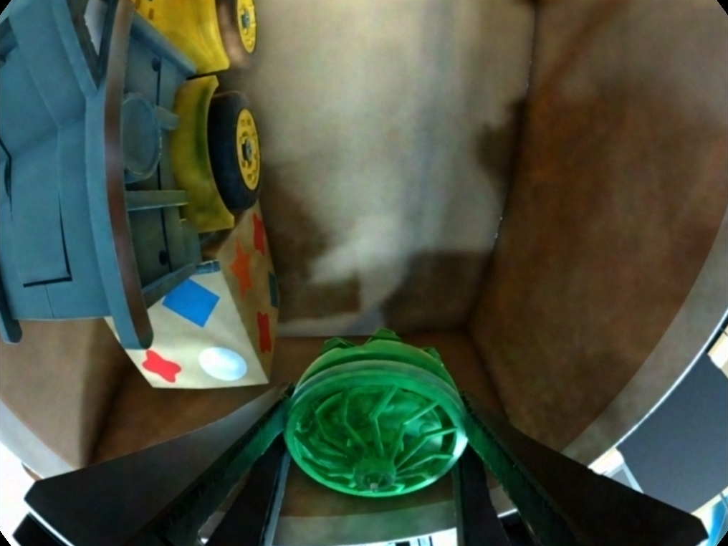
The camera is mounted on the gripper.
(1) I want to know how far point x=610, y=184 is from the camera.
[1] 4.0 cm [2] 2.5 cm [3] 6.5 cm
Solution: [3]
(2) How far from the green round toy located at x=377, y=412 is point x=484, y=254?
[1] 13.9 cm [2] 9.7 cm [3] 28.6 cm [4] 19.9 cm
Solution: [2]
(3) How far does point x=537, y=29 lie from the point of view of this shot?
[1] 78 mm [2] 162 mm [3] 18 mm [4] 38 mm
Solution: [1]
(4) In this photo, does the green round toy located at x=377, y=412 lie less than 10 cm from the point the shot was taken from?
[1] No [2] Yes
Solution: [2]
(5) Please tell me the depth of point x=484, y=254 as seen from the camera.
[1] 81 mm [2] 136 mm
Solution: [2]
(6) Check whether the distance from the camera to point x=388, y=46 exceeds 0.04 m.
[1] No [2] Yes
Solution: [2]
